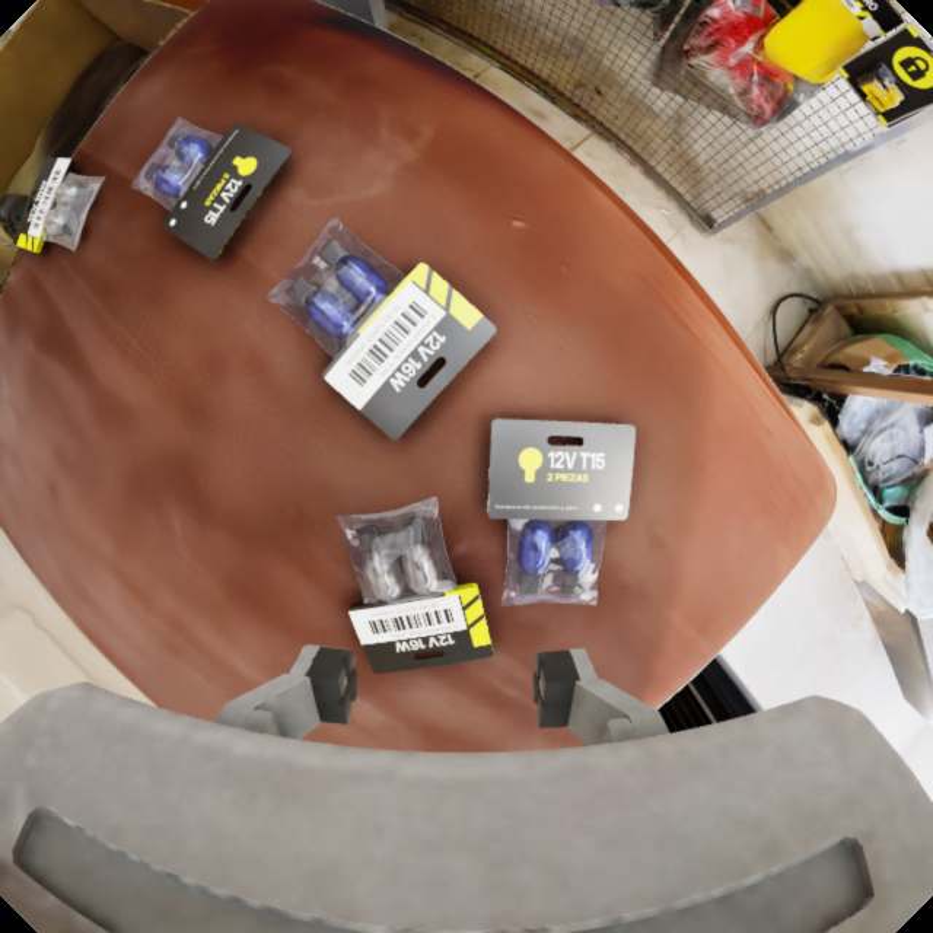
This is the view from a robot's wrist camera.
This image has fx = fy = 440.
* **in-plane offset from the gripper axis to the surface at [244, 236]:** Left 9 cm and up 15 cm.
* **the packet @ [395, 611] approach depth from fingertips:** 6 cm.
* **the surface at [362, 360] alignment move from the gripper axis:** Left 3 cm and up 9 cm.
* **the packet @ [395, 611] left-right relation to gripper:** Left.
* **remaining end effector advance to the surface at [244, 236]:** 7 cm.
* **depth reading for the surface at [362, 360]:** 16 cm.
